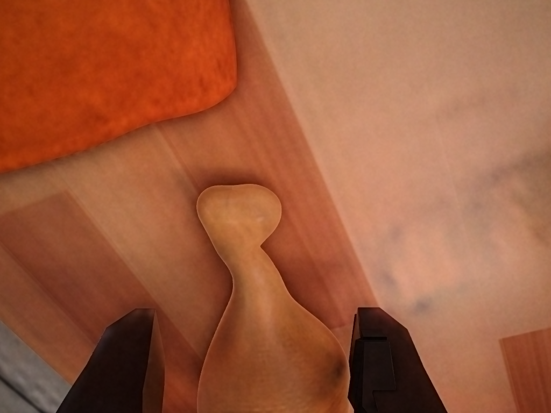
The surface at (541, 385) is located 0.103 meters from the end effector's fingertips.
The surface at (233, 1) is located 0.084 meters from the end effector's fingertips.
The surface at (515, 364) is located 0.088 meters from the end effector's fingertips.
